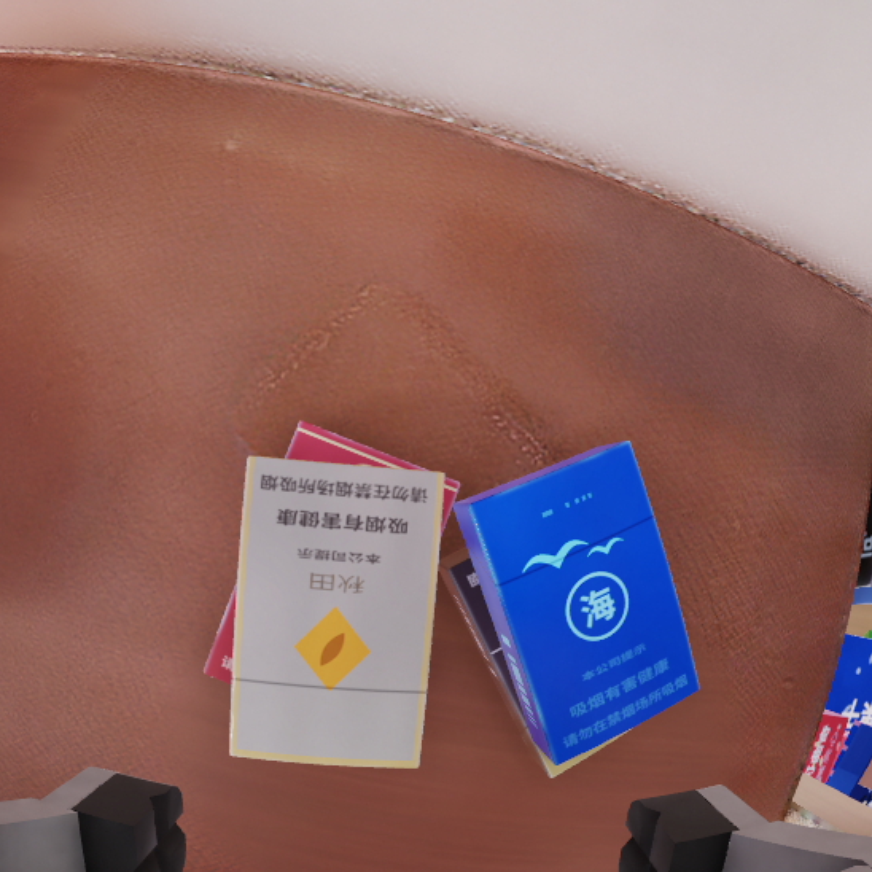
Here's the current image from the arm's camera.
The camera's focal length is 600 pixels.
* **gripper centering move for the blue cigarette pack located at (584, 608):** 5.2 centimeters right, 2.2 centimeters up.
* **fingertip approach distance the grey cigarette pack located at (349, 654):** 8.1 centimeters.
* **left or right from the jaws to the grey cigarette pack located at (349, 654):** Left.
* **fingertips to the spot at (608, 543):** 6.0 centimeters right, 4.1 centimeters up, 9.1 centimeters forward.
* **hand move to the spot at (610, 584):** 6.1 centimeters right, 2.8 centimeters up, 9.2 centimeters forward.
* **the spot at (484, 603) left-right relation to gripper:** Right.
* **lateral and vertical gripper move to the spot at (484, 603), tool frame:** 2.4 centimeters right, 2.2 centimeters up.
